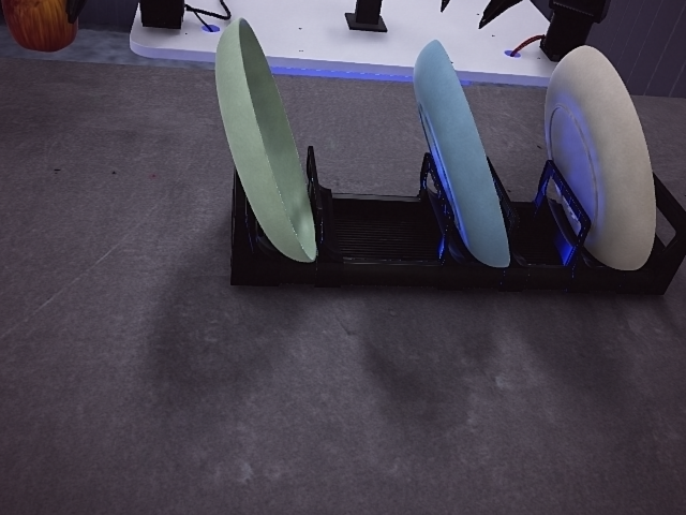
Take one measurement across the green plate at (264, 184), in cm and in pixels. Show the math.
True size ≈ 17.5 cm
Opposite edges: (226, 27), (296, 260)
Size in the image = √((296 - 226)² + (260 - 27)²) = 243 px
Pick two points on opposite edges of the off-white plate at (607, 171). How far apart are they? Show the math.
True size ≈ 18.7 cm
Opposite edges: (566, 54), (637, 269)
Size in the image = √((637 - 566)² + (269 - 54)²) = 226 px
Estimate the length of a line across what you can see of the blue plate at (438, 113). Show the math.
True size ≈ 18.0 cm
Opposite edges: (423, 49), (495, 266)
Size in the image = √((495 - 423)² + (266 - 49)²) = 229 px
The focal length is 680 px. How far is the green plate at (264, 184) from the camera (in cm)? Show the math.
Depth = focal length × true size / size in the image = 680 × 17.5 / 243 = 49.0 cm
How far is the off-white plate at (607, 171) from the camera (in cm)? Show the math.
Depth = focal length × true size / size in the image = 680 × 18.7 / 226 = 56.3 cm
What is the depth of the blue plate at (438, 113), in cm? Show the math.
Depth = focal length × true size / size in the image = 680 × 18.0 / 229 = 53.4 cm
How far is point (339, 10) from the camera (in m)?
1.09
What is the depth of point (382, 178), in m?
0.73
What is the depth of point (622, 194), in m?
0.52
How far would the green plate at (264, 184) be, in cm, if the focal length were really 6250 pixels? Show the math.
Depth = focal length × true size / size in the image = 6250 × 17.5 / 243 = 450.1 cm
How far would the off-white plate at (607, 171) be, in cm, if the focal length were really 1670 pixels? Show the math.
Depth = focal length × true size / size in the image = 1670 × 18.7 / 226 = 138.2 cm
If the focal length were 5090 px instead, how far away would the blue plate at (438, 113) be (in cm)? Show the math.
Depth = focal length × true size / size in the image = 5090 × 18.0 / 229 = 400.1 cm
